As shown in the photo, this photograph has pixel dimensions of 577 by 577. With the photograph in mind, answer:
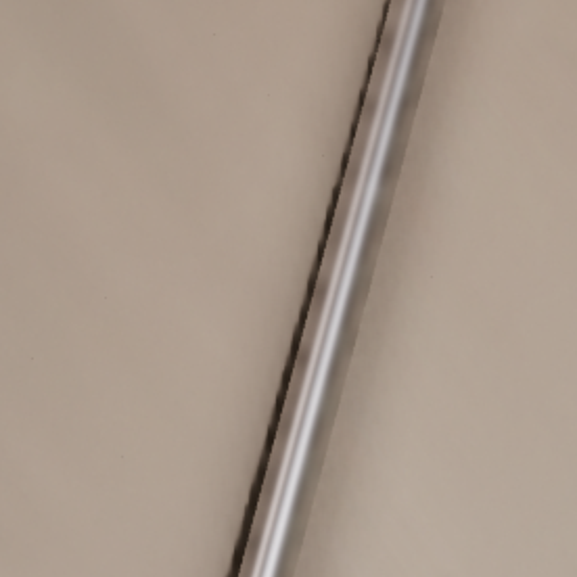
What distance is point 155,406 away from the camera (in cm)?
41.5

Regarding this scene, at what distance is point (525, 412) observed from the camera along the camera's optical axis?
1.358ft

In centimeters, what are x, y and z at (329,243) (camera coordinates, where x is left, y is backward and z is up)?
(-0.4, -40.7, 0.5)

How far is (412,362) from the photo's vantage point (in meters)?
0.414

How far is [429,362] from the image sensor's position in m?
0.414

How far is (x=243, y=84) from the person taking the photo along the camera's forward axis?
16.36 inches

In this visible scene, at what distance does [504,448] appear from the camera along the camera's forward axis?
1.357ft

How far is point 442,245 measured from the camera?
41.5cm

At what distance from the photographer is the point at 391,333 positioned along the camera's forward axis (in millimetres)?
414

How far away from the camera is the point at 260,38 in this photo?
41.6cm
